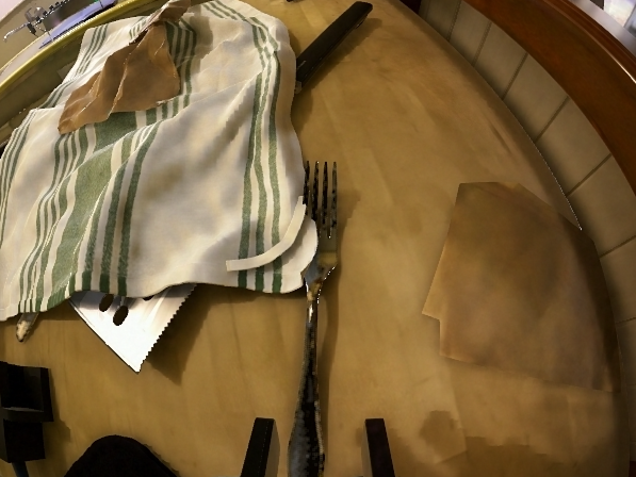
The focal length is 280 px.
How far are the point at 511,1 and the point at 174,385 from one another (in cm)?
30.0

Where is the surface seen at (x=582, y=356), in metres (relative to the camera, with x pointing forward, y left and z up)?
(0.140, -0.208, -0.094)

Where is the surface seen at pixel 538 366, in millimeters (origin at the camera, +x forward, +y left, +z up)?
(142, -155, -91)

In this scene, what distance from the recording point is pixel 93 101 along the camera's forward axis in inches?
8.57

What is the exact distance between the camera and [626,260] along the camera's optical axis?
0.540ft

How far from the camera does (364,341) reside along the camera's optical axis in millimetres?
159

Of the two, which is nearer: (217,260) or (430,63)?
(217,260)

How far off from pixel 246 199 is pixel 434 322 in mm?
150

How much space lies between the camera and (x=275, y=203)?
0.18 metres

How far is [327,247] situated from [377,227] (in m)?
0.04

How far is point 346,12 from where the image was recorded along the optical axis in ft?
0.95

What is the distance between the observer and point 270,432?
7.8 cm

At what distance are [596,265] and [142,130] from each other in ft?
1.40

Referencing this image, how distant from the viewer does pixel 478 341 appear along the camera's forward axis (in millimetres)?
154

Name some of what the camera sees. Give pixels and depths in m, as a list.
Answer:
- metal fork (309, 429): 0.134 m
- brown paper (126, 77): 0.222 m
- brown napkin (503, 244): 0.179 m

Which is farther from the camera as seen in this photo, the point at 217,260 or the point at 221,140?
the point at 221,140

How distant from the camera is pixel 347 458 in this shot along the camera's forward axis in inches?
5.12

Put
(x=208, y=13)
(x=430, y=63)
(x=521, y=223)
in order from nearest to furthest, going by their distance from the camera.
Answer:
(x=521, y=223) → (x=430, y=63) → (x=208, y=13)
